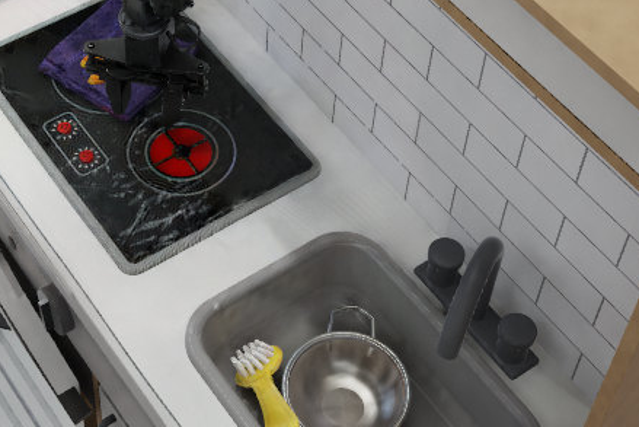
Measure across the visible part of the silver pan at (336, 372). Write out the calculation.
Real size: about 9.1 cm
Opposite edges: (285, 365), (404, 365)
Apparent size = 404 - 285 = 119 px
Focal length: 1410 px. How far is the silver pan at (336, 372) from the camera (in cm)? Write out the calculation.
Distance from the camera = focal length * real size / apparent size = 1410 * 9.1 / 119 = 107.8 cm
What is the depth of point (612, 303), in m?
0.949
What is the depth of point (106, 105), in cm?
119.7
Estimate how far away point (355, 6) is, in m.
1.079
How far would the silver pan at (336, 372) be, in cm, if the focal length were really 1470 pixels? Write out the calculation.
Distance from the camera = focal length * real size / apparent size = 1470 * 9.1 / 119 = 112.4 cm
